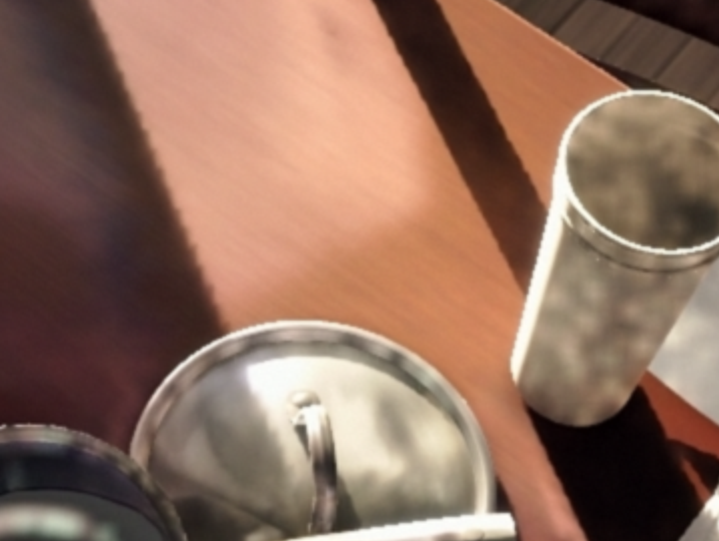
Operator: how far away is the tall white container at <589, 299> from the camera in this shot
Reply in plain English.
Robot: Looks like 105.4 centimeters.
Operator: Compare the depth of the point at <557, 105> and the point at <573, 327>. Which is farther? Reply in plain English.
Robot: The farther one is the point at <557, 105>.
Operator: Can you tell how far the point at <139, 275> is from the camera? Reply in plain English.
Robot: About 119.0 centimeters from the camera.
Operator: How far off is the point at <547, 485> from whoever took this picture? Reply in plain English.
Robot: 115.2 centimeters or so.
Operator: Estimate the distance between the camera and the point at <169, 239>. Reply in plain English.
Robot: The camera is 120.4 centimeters from the point at <169, 239>.
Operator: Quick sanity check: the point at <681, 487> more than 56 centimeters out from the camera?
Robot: Yes.
